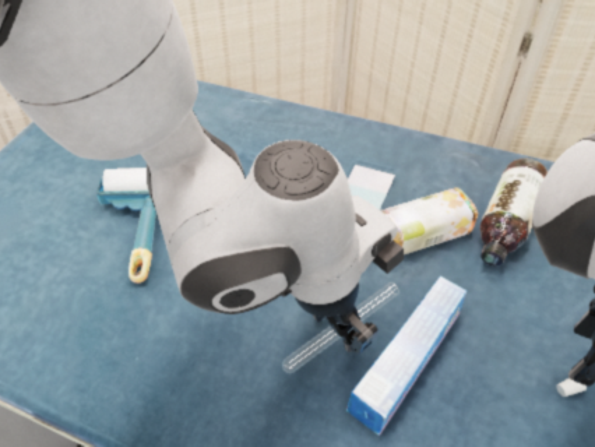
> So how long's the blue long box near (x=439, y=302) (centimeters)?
21.6 centimeters
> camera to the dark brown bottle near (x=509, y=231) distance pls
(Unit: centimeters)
80.1 centimeters
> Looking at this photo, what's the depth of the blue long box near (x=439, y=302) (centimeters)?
73.3 centimeters
